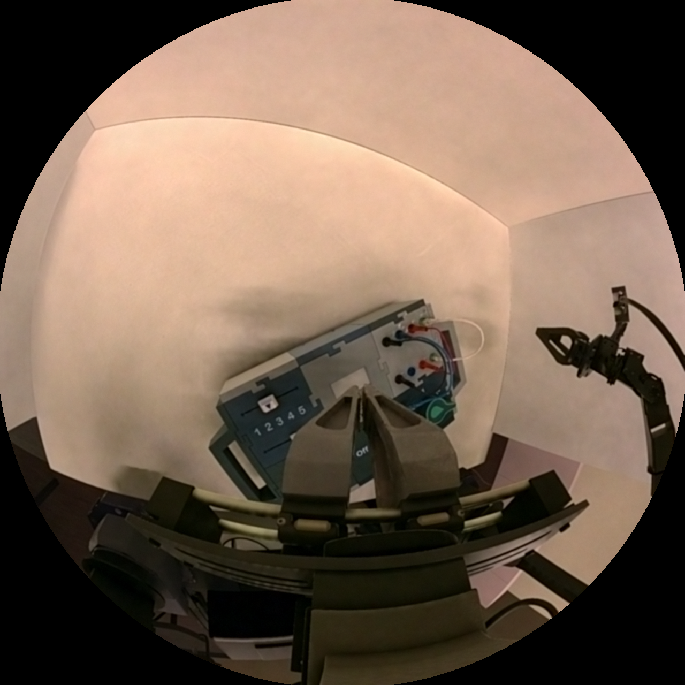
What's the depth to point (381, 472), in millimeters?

That's 101 millimeters.

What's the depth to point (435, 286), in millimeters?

That's 446 millimeters.

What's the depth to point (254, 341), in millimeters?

That's 333 millimeters.

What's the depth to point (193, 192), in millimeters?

That's 274 millimeters.

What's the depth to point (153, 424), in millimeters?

That's 278 millimeters.

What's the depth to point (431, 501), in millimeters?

That's 57 millimeters.

